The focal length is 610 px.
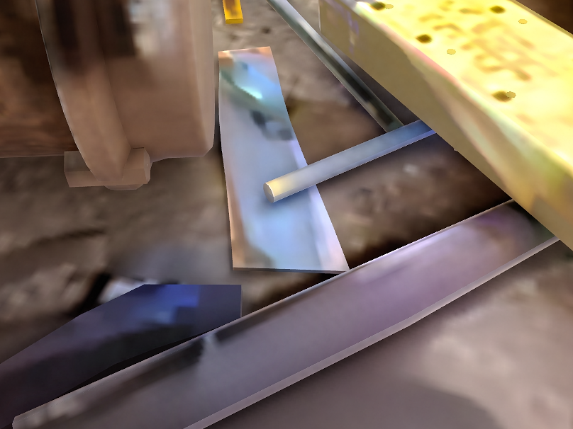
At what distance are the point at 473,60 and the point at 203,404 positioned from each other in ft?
0.526

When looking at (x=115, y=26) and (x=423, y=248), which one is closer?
(x=115, y=26)

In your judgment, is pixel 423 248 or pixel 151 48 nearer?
pixel 151 48

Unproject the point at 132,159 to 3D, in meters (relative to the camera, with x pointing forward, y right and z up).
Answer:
(0.203, -0.050, 0.018)

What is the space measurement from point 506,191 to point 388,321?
71mm

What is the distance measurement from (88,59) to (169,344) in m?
0.097

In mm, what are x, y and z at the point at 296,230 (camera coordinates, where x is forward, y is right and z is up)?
(245, 4, -6)

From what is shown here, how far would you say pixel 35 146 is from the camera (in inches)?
8.27

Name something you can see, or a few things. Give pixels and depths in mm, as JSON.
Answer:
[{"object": "flat metal blade", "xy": [267, 141], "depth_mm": 278}, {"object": "yellow bar", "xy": [230, 9], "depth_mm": 346}]

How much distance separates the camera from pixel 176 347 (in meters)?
0.190

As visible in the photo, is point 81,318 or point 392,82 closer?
point 81,318

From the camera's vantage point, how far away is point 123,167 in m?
0.202

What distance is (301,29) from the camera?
316 millimetres

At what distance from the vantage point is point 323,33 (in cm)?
30.4

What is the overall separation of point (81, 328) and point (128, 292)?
20 millimetres

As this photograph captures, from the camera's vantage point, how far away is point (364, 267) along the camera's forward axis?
0.208 meters

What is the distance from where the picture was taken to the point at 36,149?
0.698ft

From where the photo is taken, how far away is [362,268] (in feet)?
0.680
